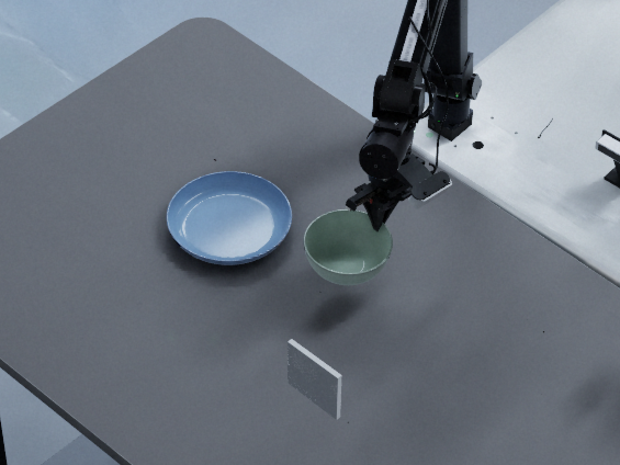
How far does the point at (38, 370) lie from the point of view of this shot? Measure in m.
3.24 meters
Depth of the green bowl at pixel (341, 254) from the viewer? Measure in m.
3.34 meters
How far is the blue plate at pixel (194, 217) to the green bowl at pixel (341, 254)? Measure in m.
0.27 meters
